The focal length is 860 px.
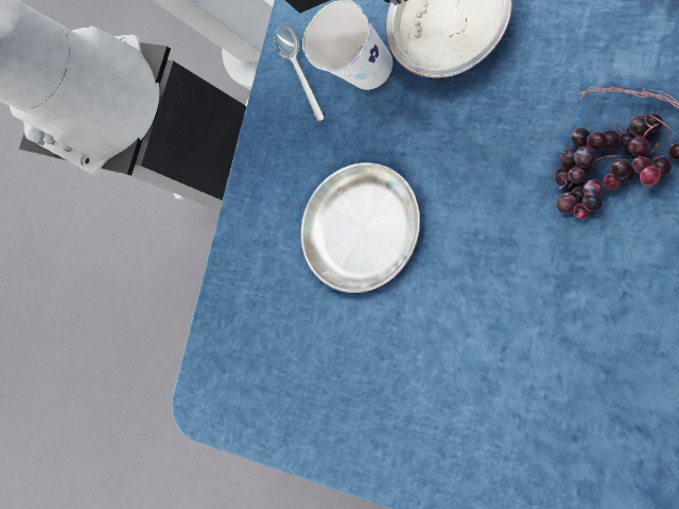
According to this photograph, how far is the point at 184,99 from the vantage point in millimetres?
1124

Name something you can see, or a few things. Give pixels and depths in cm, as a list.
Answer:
- white cup [335, 40]: 93.4 cm
- silver metal plate [355, 222]: 92.5 cm
- dark red grapes [645, 167]: 77.2 cm
- metal bowl [396, 40]: 90.2 cm
- metal spoon [286, 45]: 101.1 cm

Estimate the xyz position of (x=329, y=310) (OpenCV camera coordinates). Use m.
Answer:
(-0.011, 0.059, 0.920)

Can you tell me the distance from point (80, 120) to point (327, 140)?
30.3 cm

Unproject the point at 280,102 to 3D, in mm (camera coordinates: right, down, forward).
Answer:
(-68, -177, 1001)

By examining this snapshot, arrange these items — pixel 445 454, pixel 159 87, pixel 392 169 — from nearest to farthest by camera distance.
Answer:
1. pixel 445 454
2. pixel 392 169
3. pixel 159 87

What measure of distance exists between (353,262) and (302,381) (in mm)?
138

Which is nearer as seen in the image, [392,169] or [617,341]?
[617,341]

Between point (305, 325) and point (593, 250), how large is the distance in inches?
12.29

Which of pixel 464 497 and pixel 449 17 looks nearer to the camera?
pixel 464 497

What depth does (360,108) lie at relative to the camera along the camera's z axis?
0.950 metres

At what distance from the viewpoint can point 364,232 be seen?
3.012 ft

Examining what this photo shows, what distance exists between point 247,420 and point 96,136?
398mm

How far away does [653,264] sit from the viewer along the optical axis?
77.8cm

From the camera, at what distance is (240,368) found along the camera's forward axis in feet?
3.141

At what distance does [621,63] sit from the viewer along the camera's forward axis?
32.56 inches

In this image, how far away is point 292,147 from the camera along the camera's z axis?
3.220 feet

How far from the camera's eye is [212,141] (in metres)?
1.192
